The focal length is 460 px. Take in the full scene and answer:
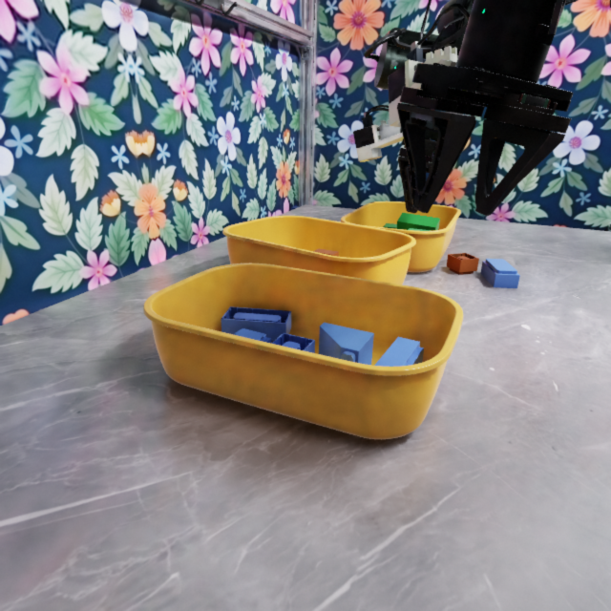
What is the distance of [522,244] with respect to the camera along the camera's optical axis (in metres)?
0.852

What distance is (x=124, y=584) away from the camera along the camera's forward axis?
8.57 inches

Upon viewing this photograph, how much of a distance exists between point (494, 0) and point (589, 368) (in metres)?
0.316

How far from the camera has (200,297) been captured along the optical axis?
44.4 cm

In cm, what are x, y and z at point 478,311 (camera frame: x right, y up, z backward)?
(20.5, -0.7, -54.4)

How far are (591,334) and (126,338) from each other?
48.4 cm

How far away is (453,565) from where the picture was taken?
231 mm

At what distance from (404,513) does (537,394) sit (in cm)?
18.5

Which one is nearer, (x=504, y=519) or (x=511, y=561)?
(x=511, y=561)

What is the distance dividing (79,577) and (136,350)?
0.236 meters

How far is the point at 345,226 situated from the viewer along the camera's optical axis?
0.671 m

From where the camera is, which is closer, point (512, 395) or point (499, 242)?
point (512, 395)

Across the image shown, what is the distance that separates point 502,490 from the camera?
279 mm

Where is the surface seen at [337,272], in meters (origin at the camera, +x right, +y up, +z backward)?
(0.036, 0.037, -0.515)

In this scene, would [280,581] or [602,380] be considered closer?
[280,581]

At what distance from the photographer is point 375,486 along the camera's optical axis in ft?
0.918

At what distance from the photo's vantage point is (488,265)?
25.64 inches
